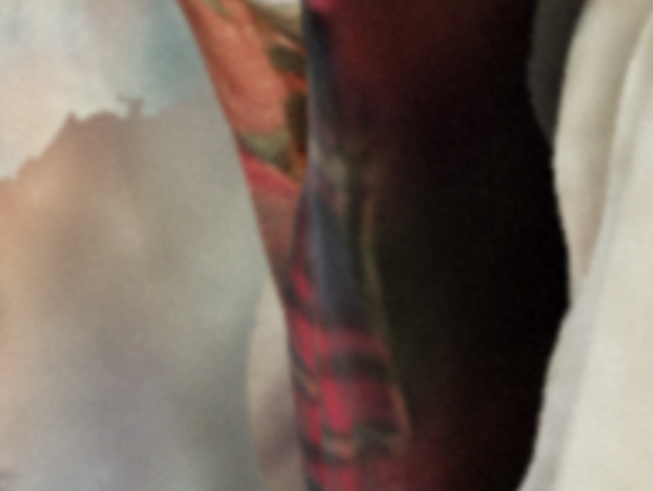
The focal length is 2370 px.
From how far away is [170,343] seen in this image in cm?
61.0

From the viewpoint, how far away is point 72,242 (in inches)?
22.81

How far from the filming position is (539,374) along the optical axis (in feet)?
1.676

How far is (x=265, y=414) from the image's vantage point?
663mm

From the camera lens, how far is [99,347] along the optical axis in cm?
59.5

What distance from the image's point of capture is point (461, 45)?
43.3cm

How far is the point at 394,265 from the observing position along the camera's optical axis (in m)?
0.458

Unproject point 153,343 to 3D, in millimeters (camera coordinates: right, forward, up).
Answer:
(-44, 604, -25)

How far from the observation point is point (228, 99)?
598 mm

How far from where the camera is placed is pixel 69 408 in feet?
1.961
